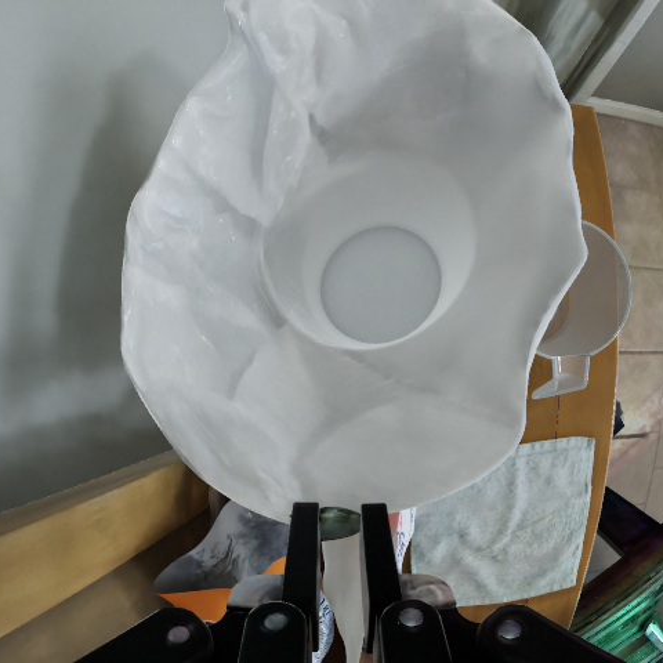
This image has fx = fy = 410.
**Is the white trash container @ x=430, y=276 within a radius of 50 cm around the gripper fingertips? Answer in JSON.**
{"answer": true}

